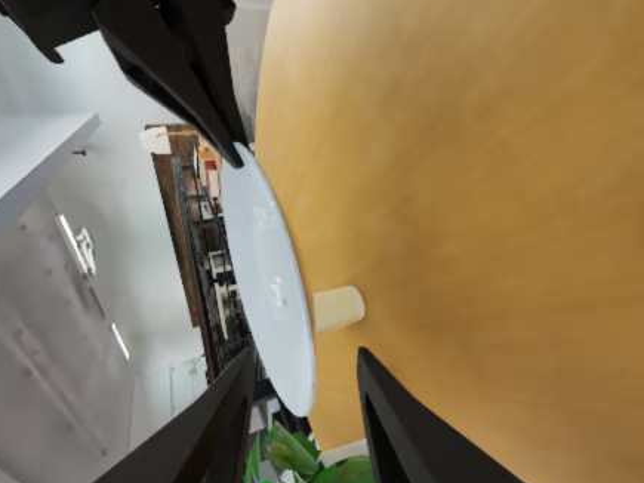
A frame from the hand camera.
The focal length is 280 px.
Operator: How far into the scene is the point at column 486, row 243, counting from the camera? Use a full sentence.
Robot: In camera coordinates, the point at column 486, row 243 has a depth of 213 mm.
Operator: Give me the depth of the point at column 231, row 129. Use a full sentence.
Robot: The depth of the point at column 231, row 129 is 136 mm.
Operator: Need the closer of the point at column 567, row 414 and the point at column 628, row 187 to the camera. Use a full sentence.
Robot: Between the point at column 567, row 414 and the point at column 628, row 187, the lens is nearest to the point at column 628, row 187.
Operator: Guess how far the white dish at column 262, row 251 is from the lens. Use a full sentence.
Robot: Seen from the camera, the white dish at column 262, row 251 lies at a depth of 188 mm.
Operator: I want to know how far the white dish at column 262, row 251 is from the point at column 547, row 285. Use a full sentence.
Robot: The distance of the white dish at column 262, row 251 from the point at column 547, row 285 is about 179 mm.
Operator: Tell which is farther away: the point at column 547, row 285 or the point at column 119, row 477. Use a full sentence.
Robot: Between the point at column 119, row 477 and the point at column 547, row 285, the one that lies farther from the camera is the point at column 547, row 285.
